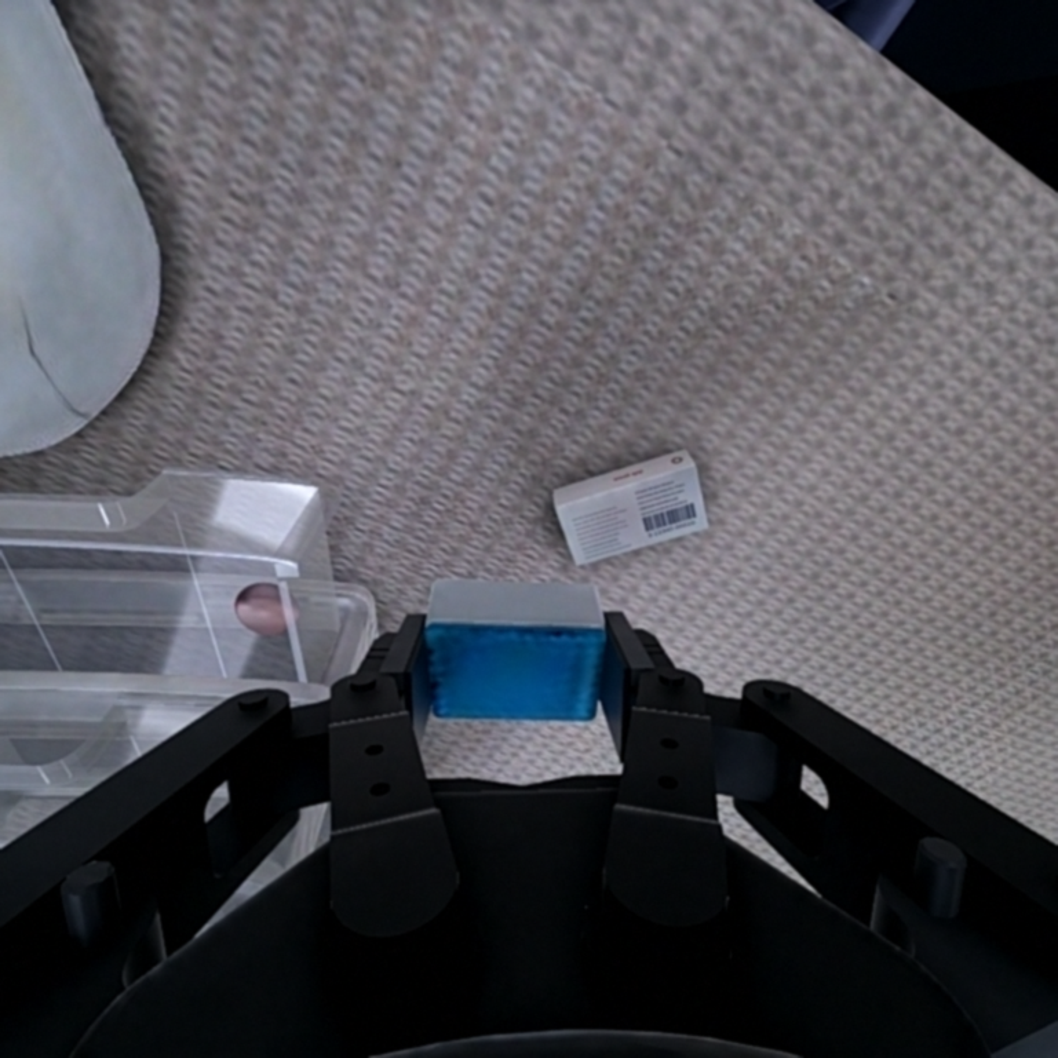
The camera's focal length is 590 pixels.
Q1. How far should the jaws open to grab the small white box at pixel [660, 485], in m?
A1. 0.033 m

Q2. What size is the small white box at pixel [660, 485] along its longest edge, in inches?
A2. 2.2 in

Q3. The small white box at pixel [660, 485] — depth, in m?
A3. 0.224 m

